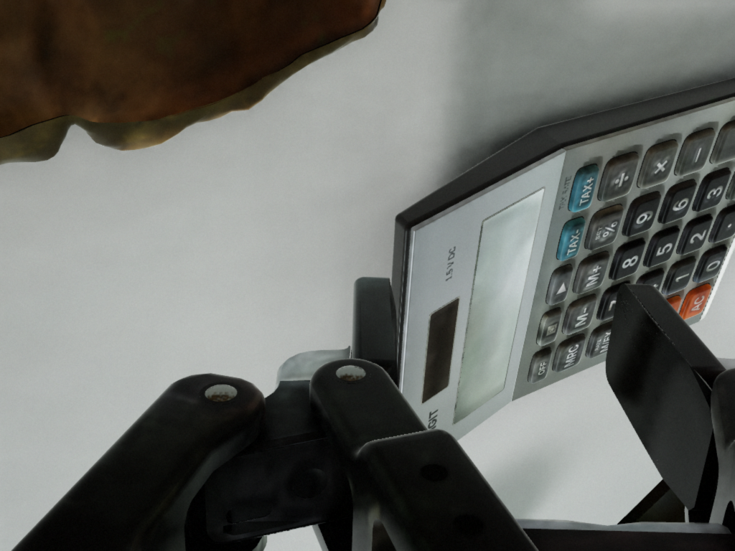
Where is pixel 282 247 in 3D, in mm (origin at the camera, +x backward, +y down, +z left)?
(-213, -7, 22)

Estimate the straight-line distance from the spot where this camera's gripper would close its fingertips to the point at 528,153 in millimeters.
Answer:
58

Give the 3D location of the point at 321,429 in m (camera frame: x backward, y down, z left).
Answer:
(-0.117, 0.022, 0.007)

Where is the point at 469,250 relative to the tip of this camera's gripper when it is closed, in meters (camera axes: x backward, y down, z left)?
(-0.038, -0.015, 0.001)

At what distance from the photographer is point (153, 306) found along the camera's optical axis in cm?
20.7

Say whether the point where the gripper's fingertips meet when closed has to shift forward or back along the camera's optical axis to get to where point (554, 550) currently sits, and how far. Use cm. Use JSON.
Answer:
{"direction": "back", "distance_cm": 7.8}

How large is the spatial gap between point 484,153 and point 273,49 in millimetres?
111

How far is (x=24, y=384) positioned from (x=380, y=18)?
4.86 inches

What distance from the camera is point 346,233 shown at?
0.220 m

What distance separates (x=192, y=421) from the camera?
108mm

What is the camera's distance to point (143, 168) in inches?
7.10

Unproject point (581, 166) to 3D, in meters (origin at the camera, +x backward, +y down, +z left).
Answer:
(-0.218, -0.029, -0.056)

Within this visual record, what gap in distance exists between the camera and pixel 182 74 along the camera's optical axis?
0.118 metres

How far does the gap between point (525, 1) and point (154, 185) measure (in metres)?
0.096

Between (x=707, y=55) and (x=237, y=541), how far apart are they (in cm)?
19.2

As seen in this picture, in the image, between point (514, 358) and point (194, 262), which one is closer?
point (194, 262)

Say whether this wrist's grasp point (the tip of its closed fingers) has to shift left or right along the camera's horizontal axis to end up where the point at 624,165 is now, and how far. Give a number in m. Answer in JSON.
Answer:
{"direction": "right", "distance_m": 0.043}

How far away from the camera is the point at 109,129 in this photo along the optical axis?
116mm

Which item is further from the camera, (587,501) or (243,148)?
(587,501)

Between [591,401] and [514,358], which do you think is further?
[591,401]

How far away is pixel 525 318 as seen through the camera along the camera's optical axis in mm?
251

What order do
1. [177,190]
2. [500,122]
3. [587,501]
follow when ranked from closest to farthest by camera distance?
[177,190], [500,122], [587,501]

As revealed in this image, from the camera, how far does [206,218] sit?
196 millimetres

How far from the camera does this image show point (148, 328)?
21.1cm

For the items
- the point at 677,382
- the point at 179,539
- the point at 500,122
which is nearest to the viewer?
the point at 179,539

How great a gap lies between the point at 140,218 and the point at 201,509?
3.57 inches

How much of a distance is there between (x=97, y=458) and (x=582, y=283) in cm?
15.1
